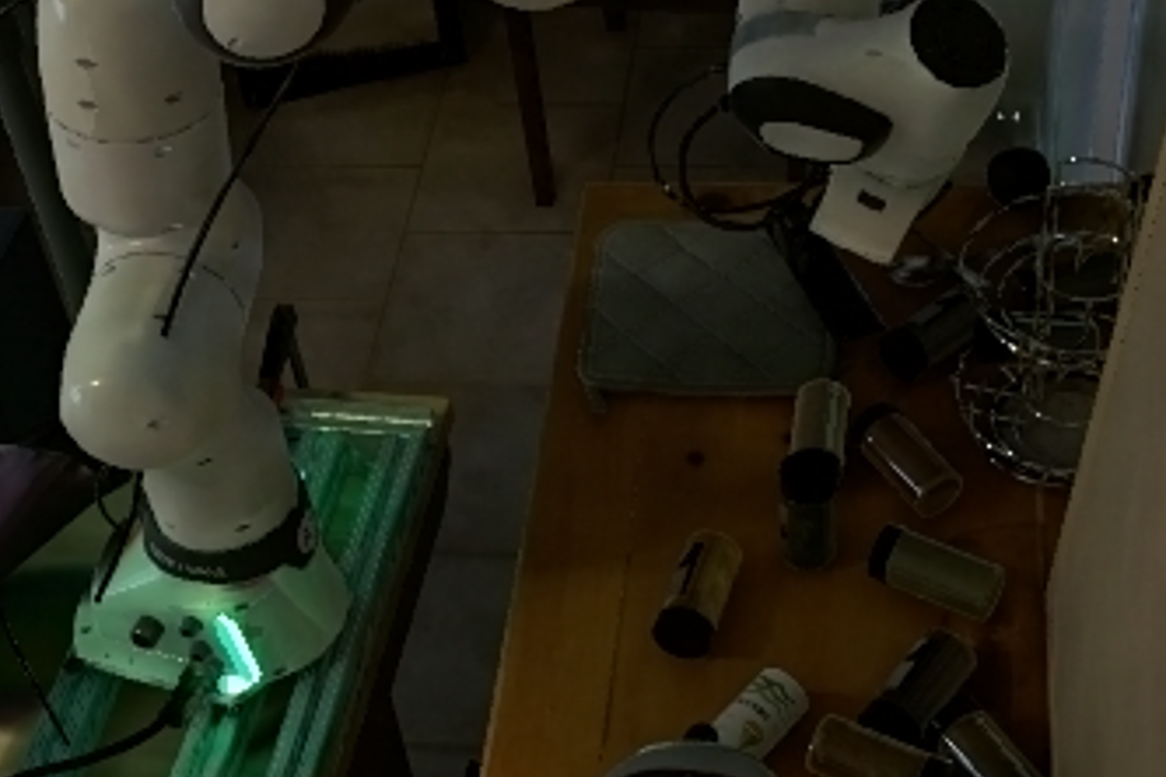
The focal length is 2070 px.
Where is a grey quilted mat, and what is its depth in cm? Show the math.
Pixel: (691, 323)
Endpoints: (585, 321), (807, 297)
Apparent size = √((807 - 585)² + (321 - 297)²) = 223 px
Actual size ≈ 19.0 cm
Depth = focal length × actual size / apparent size = 2070 × 19.0 / 223 = 176.4 cm
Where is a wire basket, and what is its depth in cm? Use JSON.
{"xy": [1024, 432], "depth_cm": 162.5}
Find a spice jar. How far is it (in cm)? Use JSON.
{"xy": [859, 754], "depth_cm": 139.1}
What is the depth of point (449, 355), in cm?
303.2
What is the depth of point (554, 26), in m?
3.570
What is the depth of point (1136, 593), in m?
1.147
